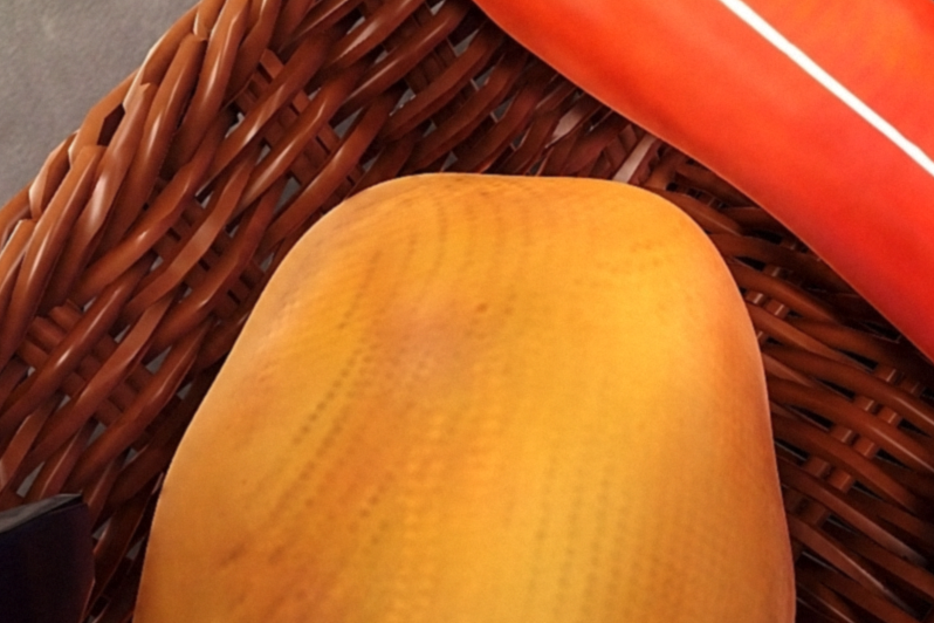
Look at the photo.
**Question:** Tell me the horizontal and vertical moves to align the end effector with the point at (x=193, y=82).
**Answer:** 4 cm to the left, 4 cm up.

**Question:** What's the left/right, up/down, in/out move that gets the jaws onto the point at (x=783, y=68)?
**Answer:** 2 cm to the right, 5 cm up, 1 cm forward.

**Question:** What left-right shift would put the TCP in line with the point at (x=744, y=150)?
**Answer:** 2 cm to the right.

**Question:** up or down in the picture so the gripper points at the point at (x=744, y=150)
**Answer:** Up.

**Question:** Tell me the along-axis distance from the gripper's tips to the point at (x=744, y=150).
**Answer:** 1 cm.

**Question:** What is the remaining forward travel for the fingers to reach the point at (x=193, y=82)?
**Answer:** 3 cm.

